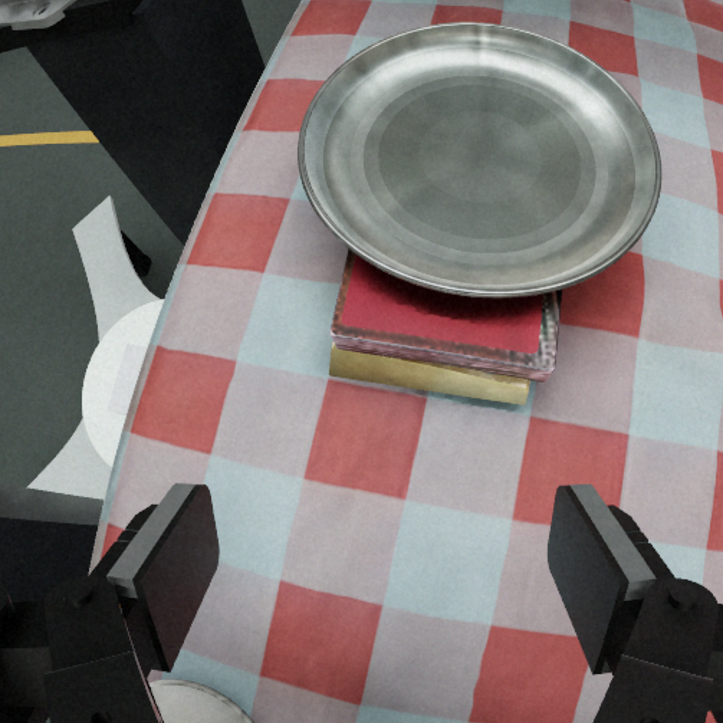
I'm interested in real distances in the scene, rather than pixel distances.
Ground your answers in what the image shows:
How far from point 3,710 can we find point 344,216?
0.17 meters

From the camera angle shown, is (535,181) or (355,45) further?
(355,45)

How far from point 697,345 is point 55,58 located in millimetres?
521

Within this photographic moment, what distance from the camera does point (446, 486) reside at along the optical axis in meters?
0.20

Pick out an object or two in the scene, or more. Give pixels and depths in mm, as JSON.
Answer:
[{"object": "yellow food box", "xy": [476, 383], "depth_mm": 187}, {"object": "silver plate", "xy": [462, 161], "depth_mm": 197}]

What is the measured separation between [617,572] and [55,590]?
9.0 centimetres

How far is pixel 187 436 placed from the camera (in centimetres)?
21.4

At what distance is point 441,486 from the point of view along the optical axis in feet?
0.64

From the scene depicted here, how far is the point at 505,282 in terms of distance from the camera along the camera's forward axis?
174mm

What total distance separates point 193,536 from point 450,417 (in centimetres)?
12.3

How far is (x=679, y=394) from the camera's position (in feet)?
0.63

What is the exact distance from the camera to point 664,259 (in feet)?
0.69

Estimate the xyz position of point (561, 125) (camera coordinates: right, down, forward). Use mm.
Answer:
(81, -98, 197)

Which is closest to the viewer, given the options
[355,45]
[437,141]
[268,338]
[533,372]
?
[533,372]

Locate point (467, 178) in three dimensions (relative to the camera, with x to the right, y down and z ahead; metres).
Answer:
(0.040, -0.070, 0.194)

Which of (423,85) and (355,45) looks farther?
(355,45)

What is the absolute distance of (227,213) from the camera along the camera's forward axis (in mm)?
244

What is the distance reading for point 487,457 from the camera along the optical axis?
19.5cm
